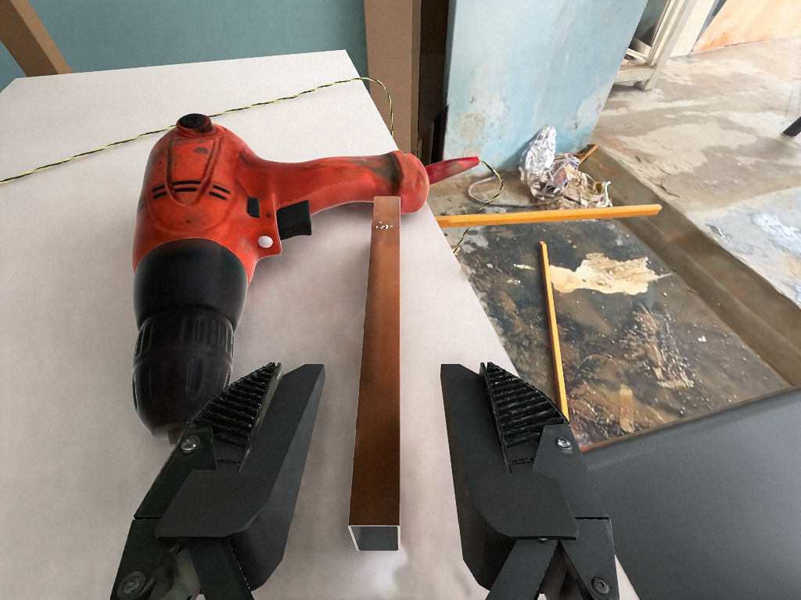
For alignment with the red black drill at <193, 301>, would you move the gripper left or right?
left
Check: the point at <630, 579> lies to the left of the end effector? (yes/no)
no
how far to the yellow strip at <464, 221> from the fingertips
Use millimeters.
about 224 millimetres
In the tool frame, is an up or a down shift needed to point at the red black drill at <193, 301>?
up
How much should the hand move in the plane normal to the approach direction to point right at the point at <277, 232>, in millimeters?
left by 72 millimetres and up by 42 millimetres
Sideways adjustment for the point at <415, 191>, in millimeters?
right by 20 millimetres
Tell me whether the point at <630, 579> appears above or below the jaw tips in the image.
below
